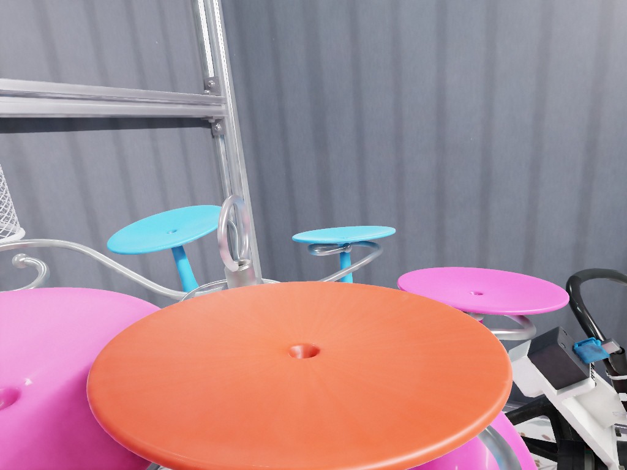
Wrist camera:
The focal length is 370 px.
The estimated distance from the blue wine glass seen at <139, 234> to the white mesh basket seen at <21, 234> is 8.0 cm.
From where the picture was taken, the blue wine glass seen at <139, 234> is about 24.1 cm away.
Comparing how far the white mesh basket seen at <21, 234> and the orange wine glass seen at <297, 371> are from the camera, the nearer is the orange wine glass.
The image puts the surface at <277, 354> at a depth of 7.4 cm.
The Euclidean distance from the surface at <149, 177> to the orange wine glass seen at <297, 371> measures 49.5 cm.
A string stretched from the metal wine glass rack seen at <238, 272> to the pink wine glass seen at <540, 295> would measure 13.6 cm.
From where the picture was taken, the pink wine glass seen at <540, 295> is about 16.7 cm away.
